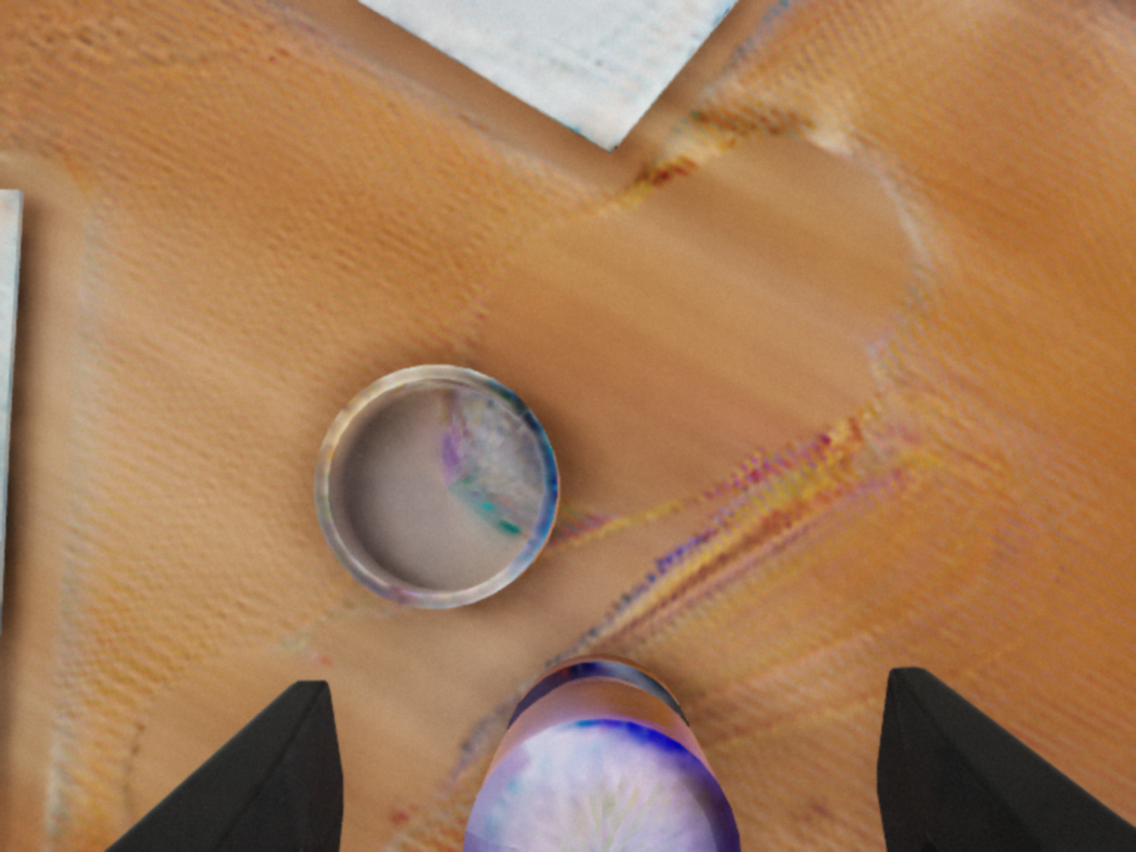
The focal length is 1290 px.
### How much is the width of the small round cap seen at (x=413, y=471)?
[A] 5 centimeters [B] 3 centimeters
[B] 3 centimeters

